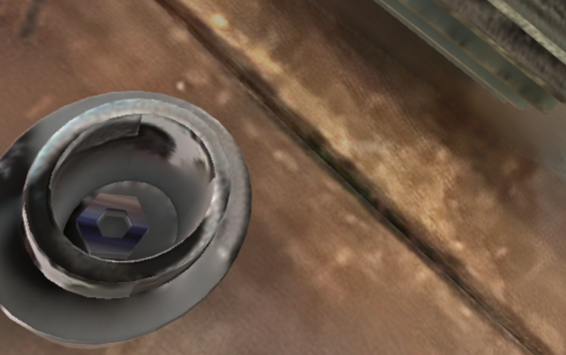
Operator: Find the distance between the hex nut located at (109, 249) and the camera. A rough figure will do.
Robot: 0.12 m.
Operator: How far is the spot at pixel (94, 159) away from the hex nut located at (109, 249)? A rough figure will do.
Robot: 0.03 m.
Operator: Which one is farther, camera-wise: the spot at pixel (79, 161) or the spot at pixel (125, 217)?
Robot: The spot at pixel (125, 217).
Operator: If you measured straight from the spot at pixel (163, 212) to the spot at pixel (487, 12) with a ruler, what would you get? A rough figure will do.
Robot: 0.15 m.
